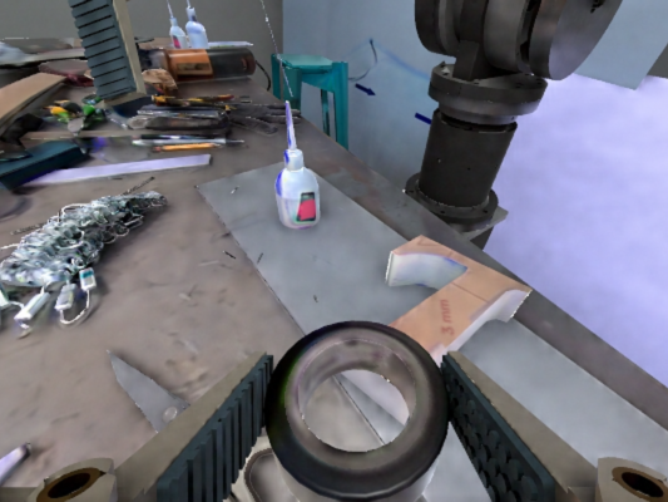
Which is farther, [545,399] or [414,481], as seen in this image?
[545,399]

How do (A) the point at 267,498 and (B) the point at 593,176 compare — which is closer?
(A) the point at 267,498

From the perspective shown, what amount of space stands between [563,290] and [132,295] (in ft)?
3.054

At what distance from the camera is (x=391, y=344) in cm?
10.5

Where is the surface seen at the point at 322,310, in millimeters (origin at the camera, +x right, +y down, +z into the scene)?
(-7, 47, 224)

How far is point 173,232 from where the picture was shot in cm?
30.2

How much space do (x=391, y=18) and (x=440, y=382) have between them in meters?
1.733

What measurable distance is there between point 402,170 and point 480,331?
143.6 cm

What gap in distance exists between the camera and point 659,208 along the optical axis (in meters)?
0.590

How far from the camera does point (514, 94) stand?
26.0 cm

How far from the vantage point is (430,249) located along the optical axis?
220 millimetres

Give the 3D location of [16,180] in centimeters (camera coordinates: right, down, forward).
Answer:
(-36.7, -8.3, 36.4)

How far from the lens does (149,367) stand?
0.199 m

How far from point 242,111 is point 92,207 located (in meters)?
0.348

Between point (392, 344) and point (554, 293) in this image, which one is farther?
point (554, 293)

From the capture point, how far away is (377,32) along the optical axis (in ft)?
4.733

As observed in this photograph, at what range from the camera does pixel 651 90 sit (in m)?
0.657
